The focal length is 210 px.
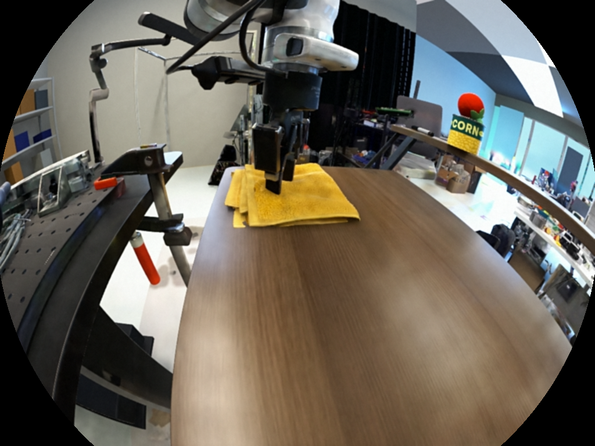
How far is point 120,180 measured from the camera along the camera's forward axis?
0.18 m

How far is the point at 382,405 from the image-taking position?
92 mm

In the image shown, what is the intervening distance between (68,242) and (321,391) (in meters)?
0.21

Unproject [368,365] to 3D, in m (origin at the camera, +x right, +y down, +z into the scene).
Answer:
(0.051, 0.102, 0.119)

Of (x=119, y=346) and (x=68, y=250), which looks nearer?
(x=68, y=250)

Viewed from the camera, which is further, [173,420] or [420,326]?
[420,326]

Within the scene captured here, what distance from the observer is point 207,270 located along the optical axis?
187 mm

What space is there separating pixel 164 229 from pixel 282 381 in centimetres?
20.5

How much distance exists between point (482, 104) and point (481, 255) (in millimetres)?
245

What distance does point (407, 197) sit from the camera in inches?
14.80

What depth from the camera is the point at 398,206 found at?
13.29 inches

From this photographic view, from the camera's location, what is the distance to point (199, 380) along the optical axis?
0.326 ft

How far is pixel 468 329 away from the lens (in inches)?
5.23

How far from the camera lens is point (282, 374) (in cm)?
11.3

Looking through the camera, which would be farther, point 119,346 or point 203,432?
point 119,346

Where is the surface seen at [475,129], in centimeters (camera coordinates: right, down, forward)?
(28.5, -15.0, 22.2)

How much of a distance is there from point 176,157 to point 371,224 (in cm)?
32.2

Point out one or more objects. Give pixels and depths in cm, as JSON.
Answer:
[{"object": "corn can", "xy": [460, 128], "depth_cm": 24.0}, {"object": "red tomato", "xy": [474, 109], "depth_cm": 21.2}, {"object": "yellow towel", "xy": [296, 202], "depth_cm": 28.5}]
